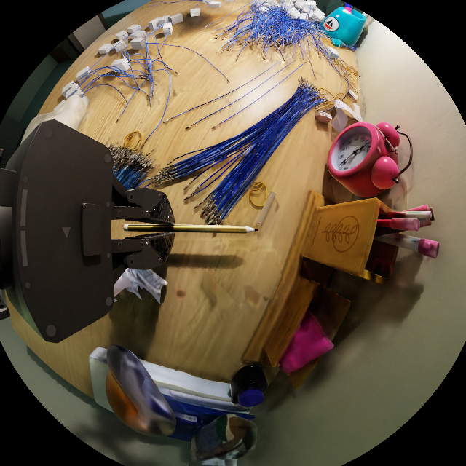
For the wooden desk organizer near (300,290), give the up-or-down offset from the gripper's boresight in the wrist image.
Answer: Down 82 mm.
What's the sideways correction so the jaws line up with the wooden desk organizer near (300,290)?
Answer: Right 159 mm.
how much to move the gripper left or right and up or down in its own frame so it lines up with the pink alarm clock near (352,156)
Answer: Right 233 mm and up 99 mm.
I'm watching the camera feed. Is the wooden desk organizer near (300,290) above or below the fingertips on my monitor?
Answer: Below.
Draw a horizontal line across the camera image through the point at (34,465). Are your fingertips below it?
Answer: No.
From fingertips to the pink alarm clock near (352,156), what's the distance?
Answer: 253 mm.
